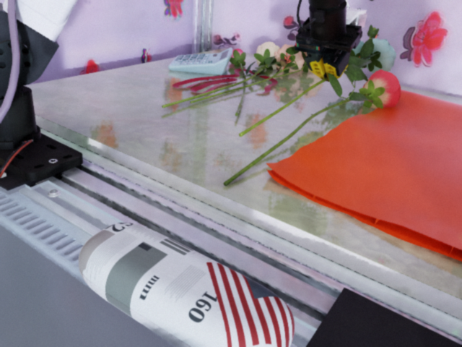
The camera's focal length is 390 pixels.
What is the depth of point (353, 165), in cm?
50.9
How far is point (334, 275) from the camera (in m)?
0.356
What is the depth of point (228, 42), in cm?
117.8
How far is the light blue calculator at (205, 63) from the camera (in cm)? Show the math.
Actual size ≈ 13.7 cm
Endpoints: (169, 69), (229, 60)
Apparent size = √((229 − 169)² + (69 − 60)²) = 61 px
Depth = focal length × actual size ÷ apparent size = 390 × 13.7 ÷ 61 = 87.6 cm
